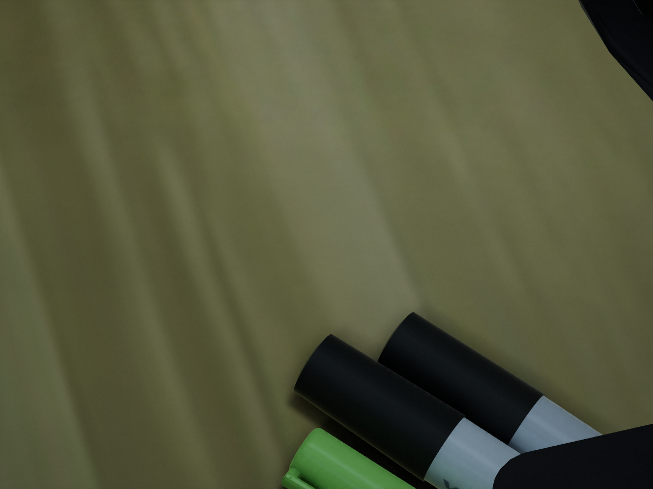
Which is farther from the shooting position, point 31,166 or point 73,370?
point 31,166

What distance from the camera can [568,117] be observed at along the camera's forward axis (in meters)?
0.645

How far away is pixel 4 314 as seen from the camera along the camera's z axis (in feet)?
1.825

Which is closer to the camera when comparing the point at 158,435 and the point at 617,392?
the point at 158,435

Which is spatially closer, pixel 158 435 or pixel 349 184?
pixel 158 435

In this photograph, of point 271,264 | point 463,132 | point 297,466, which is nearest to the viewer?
point 297,466

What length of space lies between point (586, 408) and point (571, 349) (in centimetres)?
1.7

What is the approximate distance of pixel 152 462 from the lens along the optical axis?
0.540 m

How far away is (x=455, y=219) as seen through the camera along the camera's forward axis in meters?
0.611

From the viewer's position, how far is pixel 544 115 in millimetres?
643

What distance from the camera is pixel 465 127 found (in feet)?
2.076

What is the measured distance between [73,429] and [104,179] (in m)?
0.075

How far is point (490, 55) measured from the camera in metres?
0.653

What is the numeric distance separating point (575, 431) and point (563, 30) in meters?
0.151

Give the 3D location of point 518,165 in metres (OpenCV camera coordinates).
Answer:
(0.049, -0.020, 0.629)

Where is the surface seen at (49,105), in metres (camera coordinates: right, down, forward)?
(-0.067, -0.034, 0.601)

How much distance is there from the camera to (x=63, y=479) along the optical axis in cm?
53.1

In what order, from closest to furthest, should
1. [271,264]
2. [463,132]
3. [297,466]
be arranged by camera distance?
[297,466] < [271,264] < [463,132]

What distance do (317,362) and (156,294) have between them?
0.045m

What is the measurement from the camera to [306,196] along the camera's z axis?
603mm

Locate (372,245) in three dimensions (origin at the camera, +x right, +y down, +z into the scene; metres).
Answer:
(0.011, 0.000, 0.598)

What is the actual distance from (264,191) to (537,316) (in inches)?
2.87

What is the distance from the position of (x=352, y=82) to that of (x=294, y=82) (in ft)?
0.051
